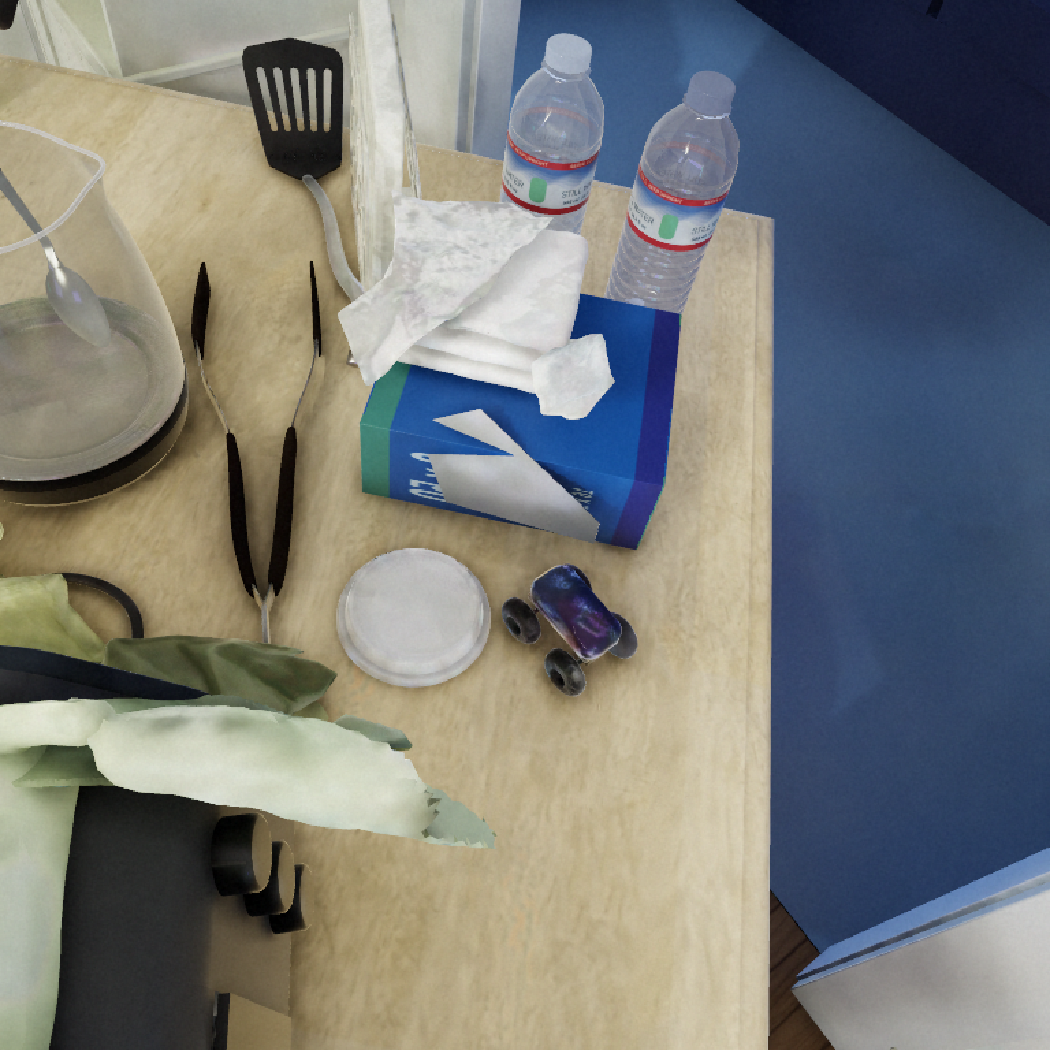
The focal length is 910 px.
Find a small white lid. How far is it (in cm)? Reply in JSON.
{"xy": [404, 641], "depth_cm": 52.6}
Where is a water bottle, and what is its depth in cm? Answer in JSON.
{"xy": [677, 196], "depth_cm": 59.6}
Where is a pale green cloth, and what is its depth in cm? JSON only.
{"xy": [244, 763], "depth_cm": 28.2}
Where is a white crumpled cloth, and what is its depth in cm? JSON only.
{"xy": [480, 274], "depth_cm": 53.3}
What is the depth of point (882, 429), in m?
1.929
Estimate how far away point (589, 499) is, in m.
0.562
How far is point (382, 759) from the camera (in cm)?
31.1
